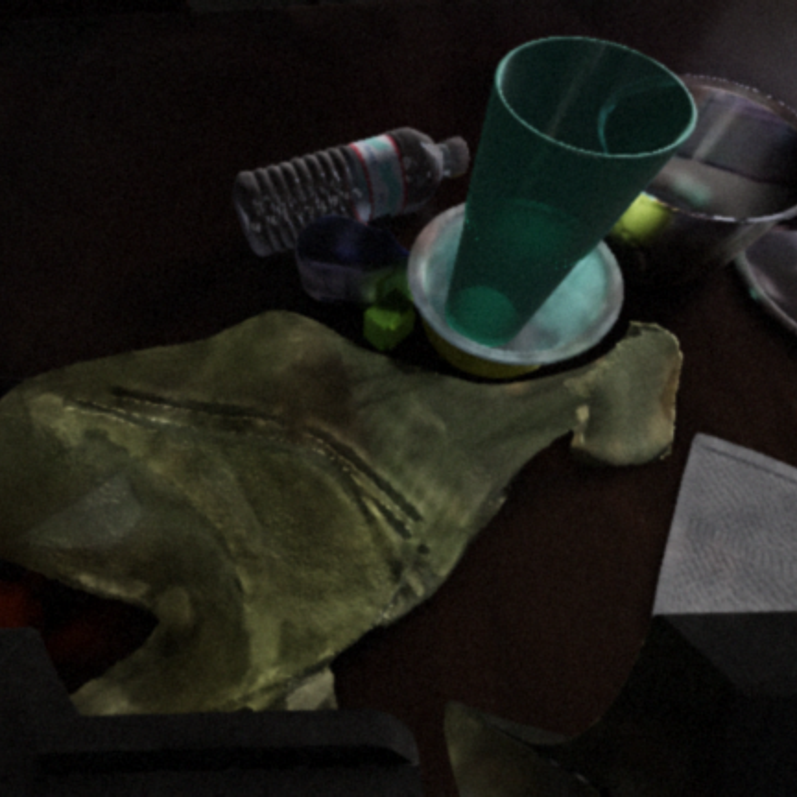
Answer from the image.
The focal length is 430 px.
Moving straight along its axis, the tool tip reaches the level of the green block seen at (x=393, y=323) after 0.201 meters.
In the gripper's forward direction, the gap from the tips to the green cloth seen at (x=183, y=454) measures 0.127 meters.
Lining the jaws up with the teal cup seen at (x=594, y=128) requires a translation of 0.134 meters right and 0.215 meters up.
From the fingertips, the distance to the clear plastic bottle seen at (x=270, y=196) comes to 0.314 meters.
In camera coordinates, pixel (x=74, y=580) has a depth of 0.236 meters.
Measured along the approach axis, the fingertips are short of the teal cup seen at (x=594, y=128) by 0.148 meters.
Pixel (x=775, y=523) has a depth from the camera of 0.271 meters.
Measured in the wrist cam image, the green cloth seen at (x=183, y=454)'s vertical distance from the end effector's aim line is 0.040 meters up.
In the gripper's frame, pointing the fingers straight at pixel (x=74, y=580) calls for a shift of 0.148 meters left and 0.022 meters down.
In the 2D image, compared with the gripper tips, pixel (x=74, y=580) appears higher.
